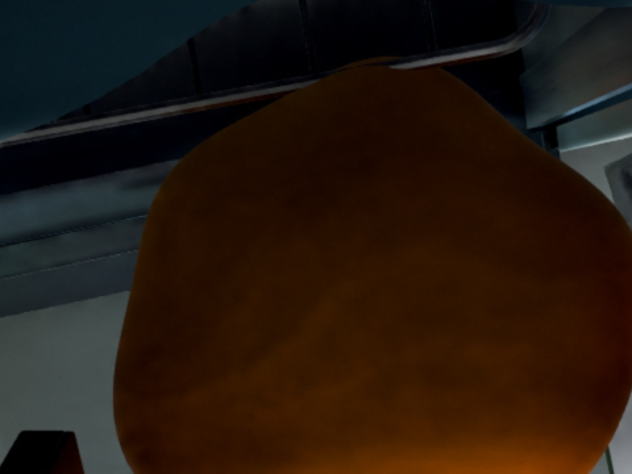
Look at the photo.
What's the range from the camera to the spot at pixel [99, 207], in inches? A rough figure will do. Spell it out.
six inches

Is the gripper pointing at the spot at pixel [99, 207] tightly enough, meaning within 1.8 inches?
no

